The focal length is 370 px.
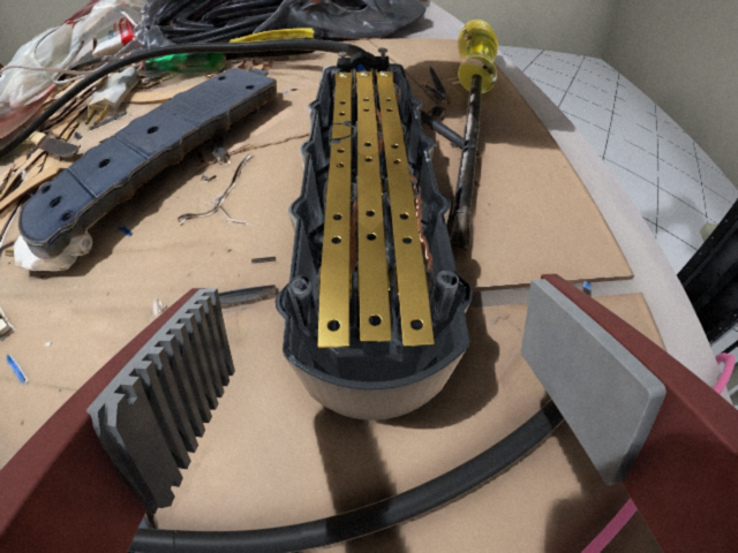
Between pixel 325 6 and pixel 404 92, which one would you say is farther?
pixel 325 6

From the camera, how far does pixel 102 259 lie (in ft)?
0.494

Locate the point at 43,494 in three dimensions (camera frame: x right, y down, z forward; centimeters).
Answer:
(-3.3, 2.2, 2.3)

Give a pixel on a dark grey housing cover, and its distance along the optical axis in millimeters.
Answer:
(138, 150), 163 millimeters

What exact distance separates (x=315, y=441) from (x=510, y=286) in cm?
9.2

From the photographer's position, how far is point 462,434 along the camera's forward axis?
0.106 m

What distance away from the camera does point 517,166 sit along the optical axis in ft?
0.596

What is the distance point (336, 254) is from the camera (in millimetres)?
94

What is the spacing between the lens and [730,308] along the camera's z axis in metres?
0.407

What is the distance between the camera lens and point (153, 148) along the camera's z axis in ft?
0.539

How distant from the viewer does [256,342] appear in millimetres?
126

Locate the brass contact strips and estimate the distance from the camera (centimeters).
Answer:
(330, 272), 9.1 centimeters

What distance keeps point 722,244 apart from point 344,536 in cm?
67.5

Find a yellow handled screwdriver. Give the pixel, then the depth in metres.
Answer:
(473, 58), 0.211 metres

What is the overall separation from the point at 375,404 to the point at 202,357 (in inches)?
1.89

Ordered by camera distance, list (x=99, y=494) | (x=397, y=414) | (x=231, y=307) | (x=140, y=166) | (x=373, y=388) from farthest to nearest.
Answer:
(x=140, y=166)
(x=231, y=307)
(x=397, y=414)
(x=373, y=388)
(x=99, y=494)

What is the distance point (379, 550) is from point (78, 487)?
0.284 feet

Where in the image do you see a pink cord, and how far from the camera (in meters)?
(620,520), 0.076 meters

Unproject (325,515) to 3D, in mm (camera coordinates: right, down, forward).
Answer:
(-12, 69, 93)

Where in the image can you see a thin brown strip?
(81, 108)

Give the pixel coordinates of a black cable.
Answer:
(150, 539)

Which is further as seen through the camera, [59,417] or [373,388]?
[373,388]

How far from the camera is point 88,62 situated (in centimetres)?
31.5
